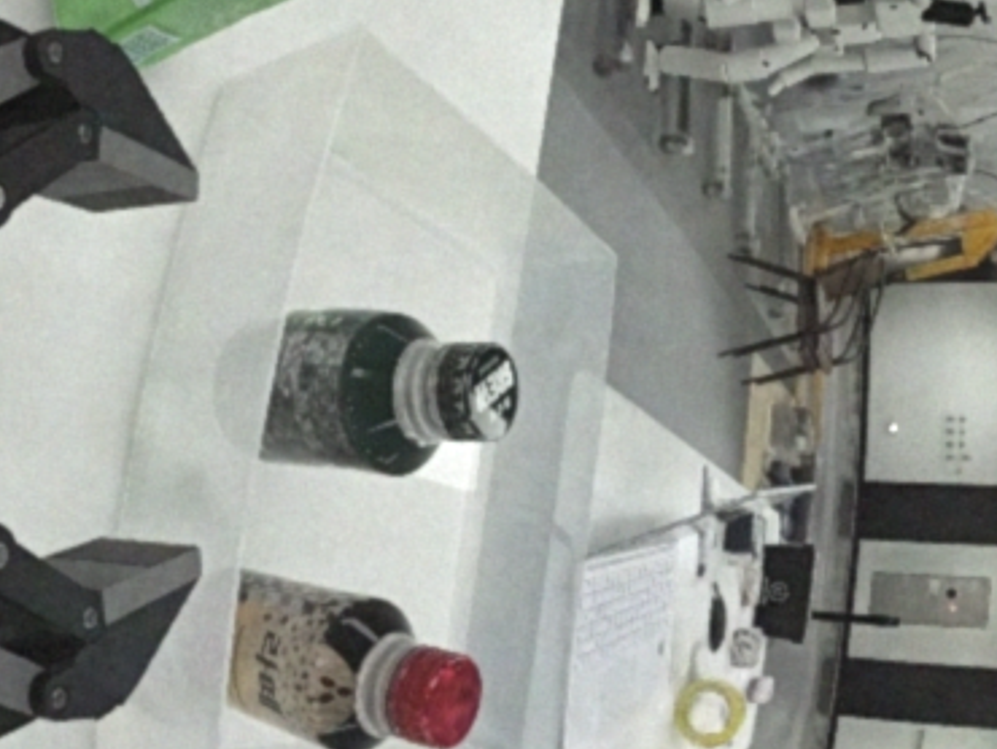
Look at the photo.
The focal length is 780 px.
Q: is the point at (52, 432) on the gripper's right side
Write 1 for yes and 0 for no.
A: 0
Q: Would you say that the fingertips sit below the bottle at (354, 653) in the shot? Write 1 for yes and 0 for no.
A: 0
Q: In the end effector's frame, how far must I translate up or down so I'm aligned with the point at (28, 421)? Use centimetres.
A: Down: 1.7 centimetres
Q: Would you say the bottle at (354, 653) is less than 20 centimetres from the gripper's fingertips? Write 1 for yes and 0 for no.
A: 1
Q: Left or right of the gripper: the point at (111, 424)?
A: Left
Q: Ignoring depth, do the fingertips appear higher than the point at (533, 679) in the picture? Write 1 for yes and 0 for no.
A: 1
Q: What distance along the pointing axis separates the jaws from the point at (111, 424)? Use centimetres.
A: About 12.2 centimetres
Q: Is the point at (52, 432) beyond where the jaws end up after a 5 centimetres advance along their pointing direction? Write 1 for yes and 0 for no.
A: 1
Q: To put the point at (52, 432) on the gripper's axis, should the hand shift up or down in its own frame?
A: Down
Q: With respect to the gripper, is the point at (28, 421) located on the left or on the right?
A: Left
